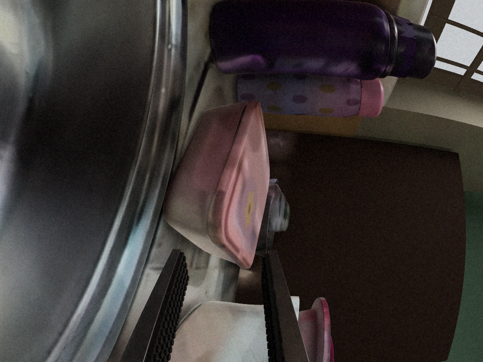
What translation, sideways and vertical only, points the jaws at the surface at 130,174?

2.4 inches to the left, 1.7 inches up

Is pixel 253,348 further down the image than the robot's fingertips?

yes

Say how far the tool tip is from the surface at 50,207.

5.4 inches

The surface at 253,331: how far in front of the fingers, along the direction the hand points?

1.4 inches

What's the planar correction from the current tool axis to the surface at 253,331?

0.8 inches to the right, 4.8 inches down

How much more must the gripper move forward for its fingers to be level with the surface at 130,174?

1.3 inches

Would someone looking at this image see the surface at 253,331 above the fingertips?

no

